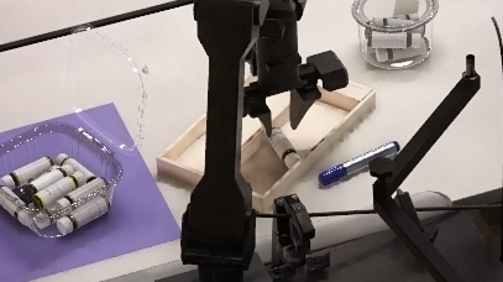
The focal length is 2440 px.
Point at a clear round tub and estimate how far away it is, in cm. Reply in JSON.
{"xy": [387, 47], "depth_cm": 354.4}
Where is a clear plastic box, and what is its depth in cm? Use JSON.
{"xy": [84, 147], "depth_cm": 337.0}
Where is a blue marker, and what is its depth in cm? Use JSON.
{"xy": [354, 162], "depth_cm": 337.9}
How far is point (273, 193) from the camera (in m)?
3.33
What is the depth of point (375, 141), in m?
3.44
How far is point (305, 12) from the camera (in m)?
3.70
